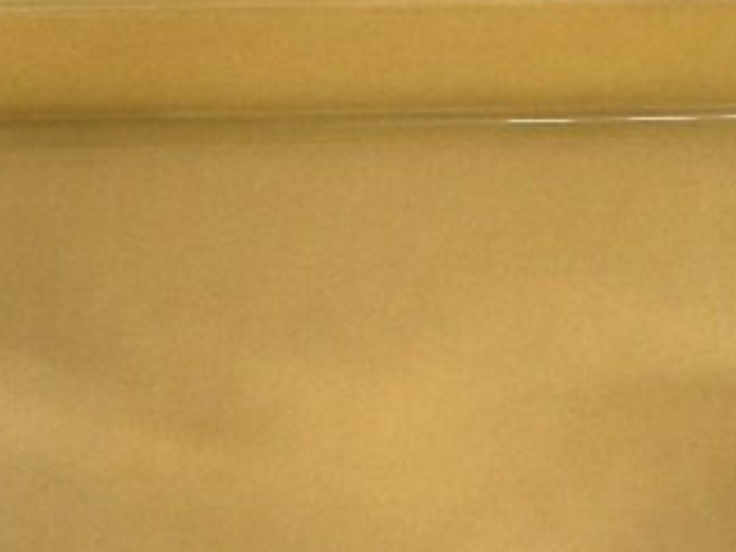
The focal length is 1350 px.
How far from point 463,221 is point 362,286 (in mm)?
17

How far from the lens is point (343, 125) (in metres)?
0.191

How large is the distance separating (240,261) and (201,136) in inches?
0.72

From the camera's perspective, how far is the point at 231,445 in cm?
19.0

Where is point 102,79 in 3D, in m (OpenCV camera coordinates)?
(-0.035, -0.026, 0.181)

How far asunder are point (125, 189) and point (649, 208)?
0.074 metres

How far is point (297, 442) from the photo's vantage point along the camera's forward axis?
0.624 ft

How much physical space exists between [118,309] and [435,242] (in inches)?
1.81

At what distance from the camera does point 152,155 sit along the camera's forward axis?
0.191 meters

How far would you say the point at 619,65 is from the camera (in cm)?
17.9

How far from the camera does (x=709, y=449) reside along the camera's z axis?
0.189m

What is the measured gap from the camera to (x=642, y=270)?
0.190 metres

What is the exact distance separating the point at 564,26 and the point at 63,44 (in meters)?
0.063

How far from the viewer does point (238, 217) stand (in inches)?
7.51

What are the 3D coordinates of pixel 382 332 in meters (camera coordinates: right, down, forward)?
(0.002, 0.008, 0.190)

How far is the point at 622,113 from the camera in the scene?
0.190m

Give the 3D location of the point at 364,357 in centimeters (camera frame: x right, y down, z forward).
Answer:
(-0.1, 1.2, 19.0)
